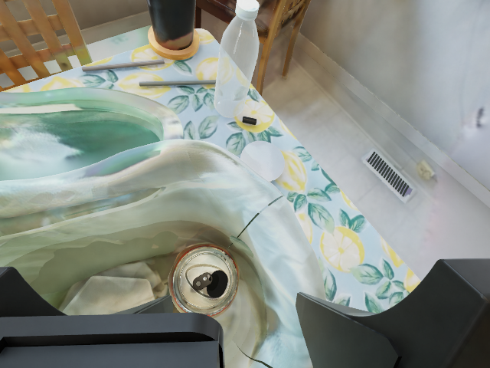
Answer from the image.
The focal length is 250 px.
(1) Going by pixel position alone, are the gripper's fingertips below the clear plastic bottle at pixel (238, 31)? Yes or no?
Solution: Yes.
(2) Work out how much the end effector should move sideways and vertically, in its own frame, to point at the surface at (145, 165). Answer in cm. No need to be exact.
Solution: The alignment correction needed for the surface at (145, 165) in the gripper frame is 6 cm to the left and 7 cm up.
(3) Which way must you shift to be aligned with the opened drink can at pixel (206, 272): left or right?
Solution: To center on the opened drink can at pixel (206, 272), the arm must translate left.
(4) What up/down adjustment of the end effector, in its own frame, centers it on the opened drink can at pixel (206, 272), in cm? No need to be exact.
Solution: The up/down move of the end effector in its own frame that lines it up with the opened drink can at pixel (206, 272) is 3 cm down.
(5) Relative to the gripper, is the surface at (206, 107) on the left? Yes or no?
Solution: Yes.
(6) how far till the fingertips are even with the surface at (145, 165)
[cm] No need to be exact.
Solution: In the gripper's forward direction, the gap from the tips to the surface at (145, 165) measures 5 cm.
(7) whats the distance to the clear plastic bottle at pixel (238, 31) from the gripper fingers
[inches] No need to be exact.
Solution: Distance from the claw tips to the clear plastic bottle at pixel (238, 31) is estimated at 12 in.
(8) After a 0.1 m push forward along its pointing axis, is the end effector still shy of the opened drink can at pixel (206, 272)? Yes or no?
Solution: No.
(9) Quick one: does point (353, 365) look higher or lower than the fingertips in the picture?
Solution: In the picture, point (353, 365) appears lower than the fingertips.
